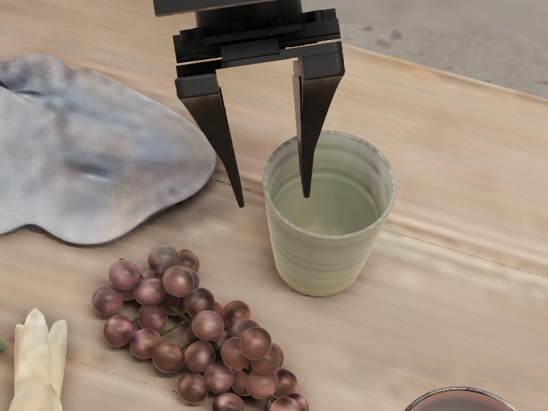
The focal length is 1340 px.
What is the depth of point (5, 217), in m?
0.825
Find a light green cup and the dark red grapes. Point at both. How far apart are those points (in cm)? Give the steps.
Light green cup: at (358, 205), depth ~ 81.7 cm
Dark red grapes: at (158, 295), depth ~ 78.1 cm
Gap across the image ~ 13.0 cm
Depth gap = 81.7 - 78.1 = 3.6 cm
Total distance = sqrt(gap across the image**2 + depth gap**2) = sqrt(13.0**2 + 3.6**2) = 13.5 cm
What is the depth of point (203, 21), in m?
0.697
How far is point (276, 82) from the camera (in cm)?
91.5
